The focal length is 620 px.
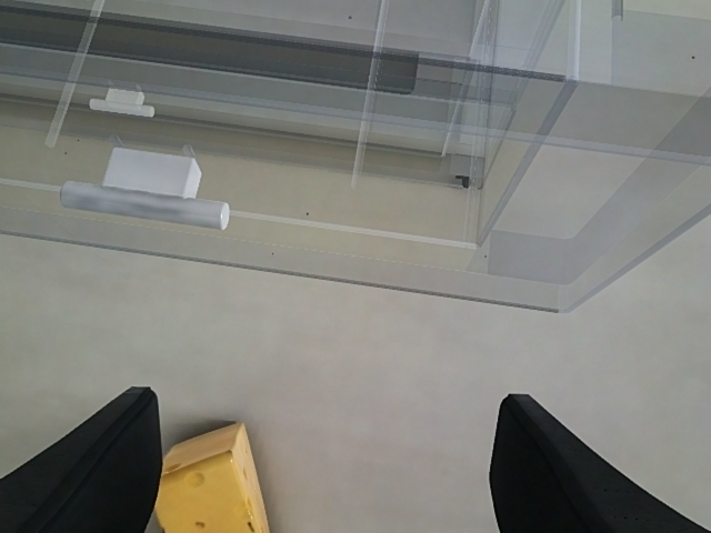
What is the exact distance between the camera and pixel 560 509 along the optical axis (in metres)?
0.089

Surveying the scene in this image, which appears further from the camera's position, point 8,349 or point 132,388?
point 8,349

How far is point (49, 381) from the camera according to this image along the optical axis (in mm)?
276

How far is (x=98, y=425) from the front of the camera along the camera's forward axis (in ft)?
0.331

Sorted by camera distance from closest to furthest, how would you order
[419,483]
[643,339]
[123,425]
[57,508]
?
[57,508], [123,425], [419,483], [643,339]

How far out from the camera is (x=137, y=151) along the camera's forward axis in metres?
0.108

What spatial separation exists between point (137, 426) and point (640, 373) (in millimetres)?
240

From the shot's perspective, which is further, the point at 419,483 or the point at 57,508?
the point at 419,483

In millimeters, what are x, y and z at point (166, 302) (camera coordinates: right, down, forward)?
(-89, 17, 289)

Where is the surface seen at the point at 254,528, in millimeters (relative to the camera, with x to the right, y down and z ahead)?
(-38, 98, 232)

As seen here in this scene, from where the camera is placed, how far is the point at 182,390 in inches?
10.83

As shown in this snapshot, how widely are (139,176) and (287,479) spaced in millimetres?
189

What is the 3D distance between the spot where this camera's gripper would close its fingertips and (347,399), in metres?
0.152

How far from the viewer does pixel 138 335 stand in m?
0.283

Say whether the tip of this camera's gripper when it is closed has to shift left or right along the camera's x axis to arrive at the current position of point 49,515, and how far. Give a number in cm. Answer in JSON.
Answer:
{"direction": "left", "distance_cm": 3.3}

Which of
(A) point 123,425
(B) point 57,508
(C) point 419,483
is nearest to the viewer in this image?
(B) point 57,508

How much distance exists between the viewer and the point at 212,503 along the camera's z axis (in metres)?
0.224

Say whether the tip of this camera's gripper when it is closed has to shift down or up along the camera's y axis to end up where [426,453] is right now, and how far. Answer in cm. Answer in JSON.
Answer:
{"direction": "down", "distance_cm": 4.8}

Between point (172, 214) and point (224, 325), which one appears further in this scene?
point (224, 325)

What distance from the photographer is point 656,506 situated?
84 millimetres

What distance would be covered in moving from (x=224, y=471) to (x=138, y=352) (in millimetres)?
87

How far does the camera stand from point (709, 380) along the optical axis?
278 millimetres

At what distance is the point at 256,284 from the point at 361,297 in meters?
0.050

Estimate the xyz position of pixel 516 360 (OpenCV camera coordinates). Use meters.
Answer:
(0.073, 0.043, 0.281)

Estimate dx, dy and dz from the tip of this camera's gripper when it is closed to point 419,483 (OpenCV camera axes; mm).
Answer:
(33, 59, 138)

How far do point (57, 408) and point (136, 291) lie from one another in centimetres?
6.1

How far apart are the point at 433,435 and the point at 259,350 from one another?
0.087 meters
